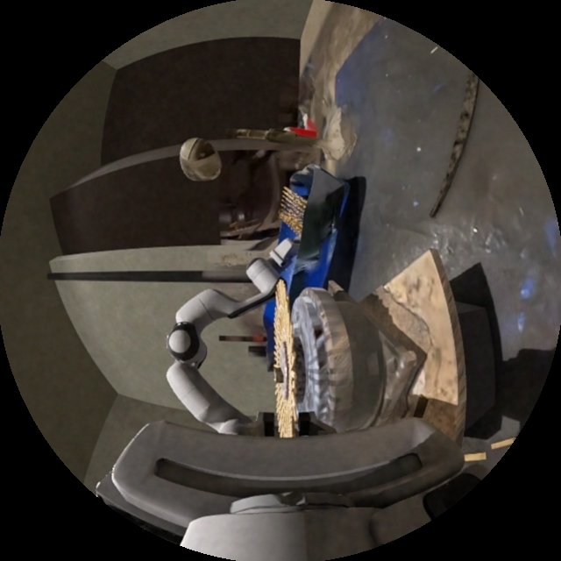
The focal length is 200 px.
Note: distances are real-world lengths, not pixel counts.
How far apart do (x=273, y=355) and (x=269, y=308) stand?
345 mm

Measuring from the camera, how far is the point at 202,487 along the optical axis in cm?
5.0

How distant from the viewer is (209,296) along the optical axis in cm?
62.4

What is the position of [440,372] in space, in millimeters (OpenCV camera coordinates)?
(138, 80, 115)

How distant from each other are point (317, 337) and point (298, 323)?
86 millimetres

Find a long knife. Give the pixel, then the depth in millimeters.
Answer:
[455,156], 186 millimeters

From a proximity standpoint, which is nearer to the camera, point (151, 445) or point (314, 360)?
point (151, 445)

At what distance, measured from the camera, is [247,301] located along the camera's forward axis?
0.670m

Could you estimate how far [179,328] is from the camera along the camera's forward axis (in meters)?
0.508

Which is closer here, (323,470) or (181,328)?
(323,470)

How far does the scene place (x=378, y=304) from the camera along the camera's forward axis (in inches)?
9.17

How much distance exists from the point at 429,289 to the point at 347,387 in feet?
0.378

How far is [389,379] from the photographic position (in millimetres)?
151

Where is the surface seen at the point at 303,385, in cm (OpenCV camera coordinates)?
(2.7, 12.4, 20.8)

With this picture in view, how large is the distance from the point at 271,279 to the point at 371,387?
57.2 centimetres

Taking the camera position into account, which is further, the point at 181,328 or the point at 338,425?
the point at 181,328

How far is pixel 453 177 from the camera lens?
208mm

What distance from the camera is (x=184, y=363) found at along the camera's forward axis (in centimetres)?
54.5
